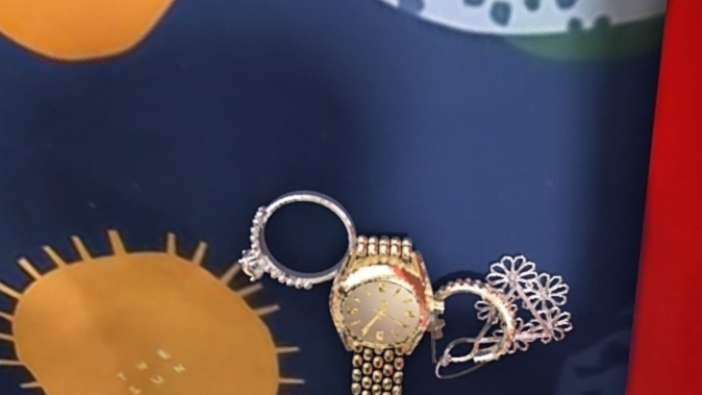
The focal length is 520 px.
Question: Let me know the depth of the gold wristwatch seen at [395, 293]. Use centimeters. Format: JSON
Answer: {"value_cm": 9.9}

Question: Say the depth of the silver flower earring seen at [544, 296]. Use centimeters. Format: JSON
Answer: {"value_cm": 10.6}

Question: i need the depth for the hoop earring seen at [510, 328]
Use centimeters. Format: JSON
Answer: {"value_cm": 10.0}

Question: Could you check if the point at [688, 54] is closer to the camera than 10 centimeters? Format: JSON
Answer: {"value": true}

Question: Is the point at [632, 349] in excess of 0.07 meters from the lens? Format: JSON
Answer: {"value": true}

